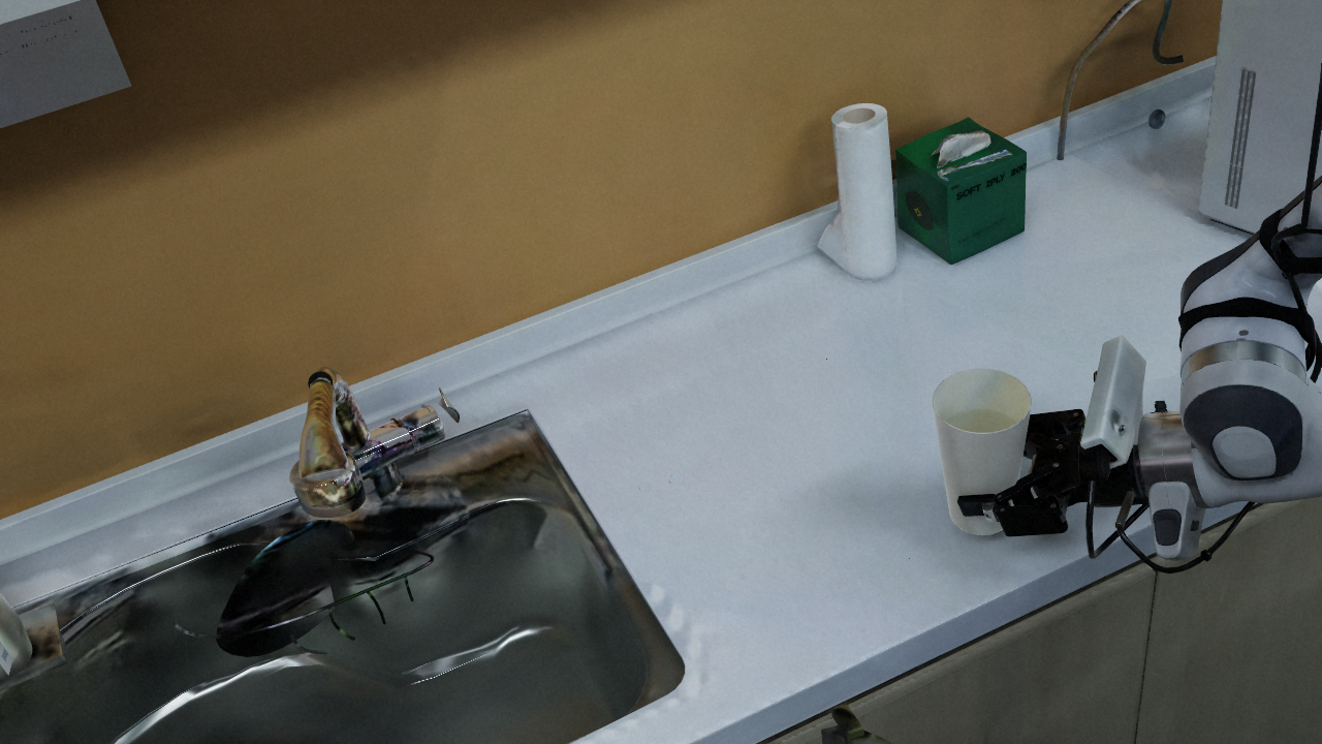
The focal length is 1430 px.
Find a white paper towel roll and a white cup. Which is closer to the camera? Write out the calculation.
White paper towel roll: at (866, 215), depth: about 168.7 cm
White cup: at (1002, 403), depth: about 132.7 cm
Depths: 132.7 < 168.7
Answer: white cup
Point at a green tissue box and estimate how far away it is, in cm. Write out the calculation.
Pixel: (992, 180)
Endpoints: (960, 121), (963, 260)
Span in pixels = sqrt((963 - 960)^2 + (260 - 121)^2) = 139 px
Actual span: about 17.8 cm
Depth = focal length * actual span / span in pixels = 1430 * 17.8 / 139 = 183.1 cm
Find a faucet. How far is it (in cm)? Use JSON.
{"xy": [342, 470], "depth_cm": 125.6}
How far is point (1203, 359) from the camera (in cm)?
113.5
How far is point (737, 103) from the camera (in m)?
1.677
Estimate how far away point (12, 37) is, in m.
1.300
